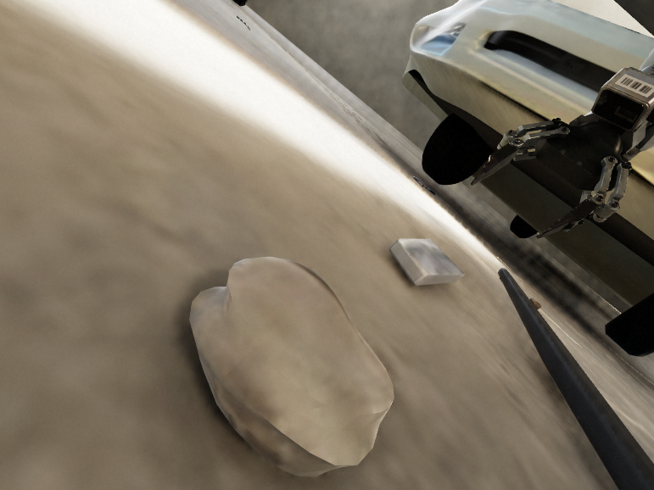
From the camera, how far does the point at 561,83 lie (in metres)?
1.440

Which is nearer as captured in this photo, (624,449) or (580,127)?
(624,449)

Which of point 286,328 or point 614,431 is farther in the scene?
point 614,431

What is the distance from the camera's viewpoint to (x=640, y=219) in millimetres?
1450

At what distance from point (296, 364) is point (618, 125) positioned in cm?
43.3

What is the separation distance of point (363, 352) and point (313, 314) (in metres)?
0.027

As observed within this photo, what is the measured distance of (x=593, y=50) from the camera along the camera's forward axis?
1.396 m

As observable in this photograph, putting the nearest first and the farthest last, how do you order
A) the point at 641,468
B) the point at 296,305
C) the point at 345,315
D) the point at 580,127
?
1. the point at 296,305
2. the point at 345,315
3. the point at 641,468
4. the point at 580,127

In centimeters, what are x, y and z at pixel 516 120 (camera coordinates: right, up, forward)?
(79.0, 52.4, 162.4)

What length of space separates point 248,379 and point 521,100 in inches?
69.48

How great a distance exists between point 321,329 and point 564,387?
34.8cm

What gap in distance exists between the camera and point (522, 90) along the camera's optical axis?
1.536 meters

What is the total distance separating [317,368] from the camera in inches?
3.57

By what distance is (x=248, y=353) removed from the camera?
0.276 feet

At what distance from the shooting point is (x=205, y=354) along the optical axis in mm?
91

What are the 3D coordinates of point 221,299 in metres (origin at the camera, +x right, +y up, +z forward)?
(-0.032, -0.016, 0.102)

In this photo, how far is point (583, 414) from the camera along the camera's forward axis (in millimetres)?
319

